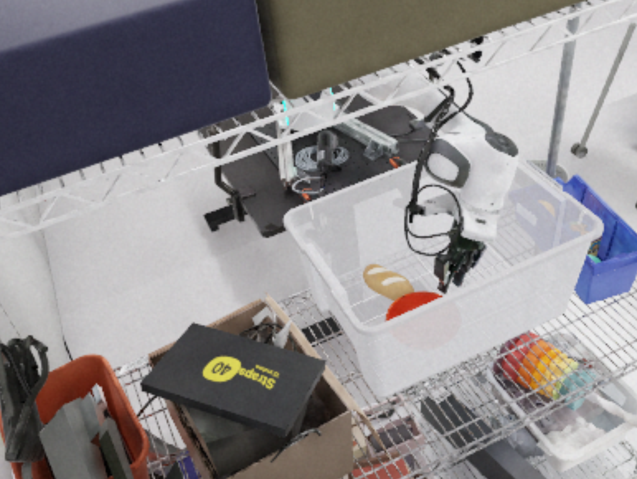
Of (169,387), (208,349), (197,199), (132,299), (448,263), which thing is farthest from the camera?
(197,199)

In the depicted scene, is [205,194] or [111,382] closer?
[111,382]

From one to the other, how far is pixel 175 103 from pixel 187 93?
0.57 inches

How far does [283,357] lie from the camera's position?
1.201m

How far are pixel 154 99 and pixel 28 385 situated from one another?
0.734 m

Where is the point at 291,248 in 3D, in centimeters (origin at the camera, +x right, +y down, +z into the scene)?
(-11.2, 3.7, 283.8)

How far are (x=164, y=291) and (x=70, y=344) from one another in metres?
0.399

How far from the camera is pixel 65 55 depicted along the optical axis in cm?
58.9

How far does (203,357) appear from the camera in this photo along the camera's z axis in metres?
1.194

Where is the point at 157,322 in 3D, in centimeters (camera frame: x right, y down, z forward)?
(-60.8, 31.5, 261.1)

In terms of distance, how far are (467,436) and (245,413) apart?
3.124 feet

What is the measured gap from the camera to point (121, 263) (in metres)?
2.884

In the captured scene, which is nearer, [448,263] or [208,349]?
[208,349]

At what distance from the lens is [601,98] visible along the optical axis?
2837mm

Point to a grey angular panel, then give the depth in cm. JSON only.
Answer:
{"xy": [73, 438], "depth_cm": 101.3}

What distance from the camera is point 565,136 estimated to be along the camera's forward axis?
3.204 metres

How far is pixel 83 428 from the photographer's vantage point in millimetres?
1119

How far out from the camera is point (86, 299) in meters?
2.745

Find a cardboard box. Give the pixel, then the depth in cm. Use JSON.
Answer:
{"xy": [240, 468], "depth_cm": 114.6}
